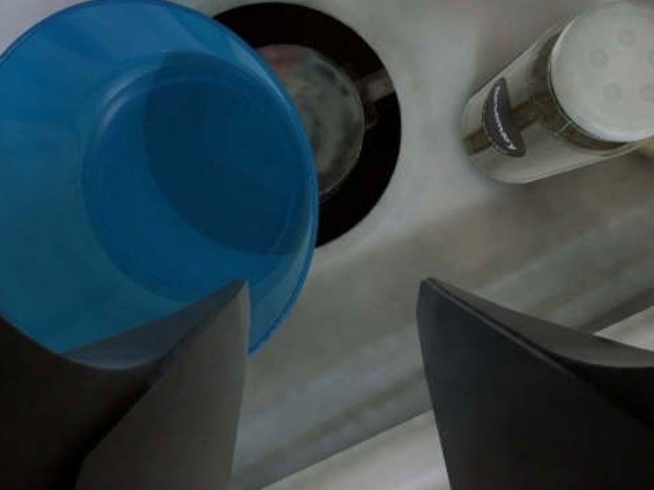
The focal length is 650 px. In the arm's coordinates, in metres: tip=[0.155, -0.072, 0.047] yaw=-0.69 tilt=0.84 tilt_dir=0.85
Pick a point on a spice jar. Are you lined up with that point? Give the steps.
Spice jar: pixel (508, 129)
Going straight down, the gripper lands at: (311, 275)
Offset right in the picture ≈ 0.061 m
Offset up in the picture ≈ 0.048 m
Picture right, in the arm's axes = (cos(yaw), sin(yaw)) = (cos(-0.69), sin(-0.69)) = (0.771, -0.637)
Picture up, in the arm's axes = (-sin(yaw), cos(yaw)) = (0.637, 0.771)
Move = offset right × picture right + offset up × picture up = 0.061 × (0.771, -0.637) + 0.048 × (0.637, 0.771) = (0.078, -0.002) m
New position = tip + move = (0.155, -0.072) + (0.078, -0.002) = (0.233, -0.074) m
Length of the move = √(0.078² + (-0.002)²) = 0.078 m
Lined up (within 0.02 m)? 0.078 ≥ 0.02, so no
